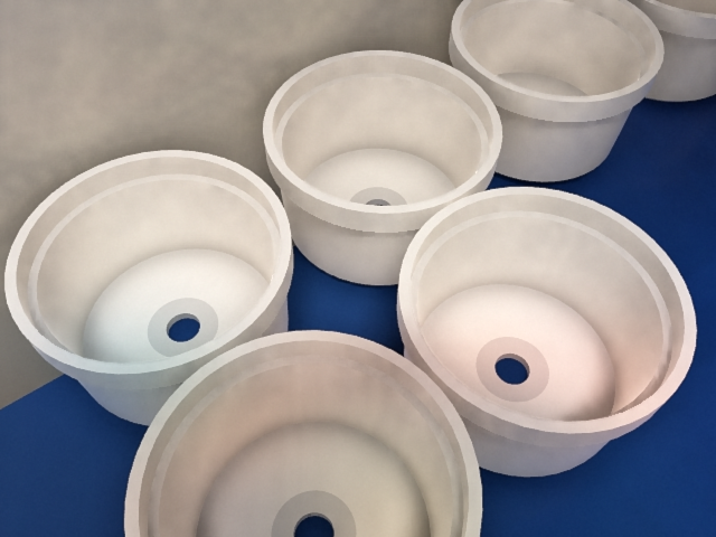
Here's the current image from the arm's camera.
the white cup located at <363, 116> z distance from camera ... 6.4in
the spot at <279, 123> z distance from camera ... 5.7in
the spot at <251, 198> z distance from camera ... 5.2in
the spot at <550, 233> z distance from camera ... 5.2in
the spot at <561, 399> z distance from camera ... 5.1in
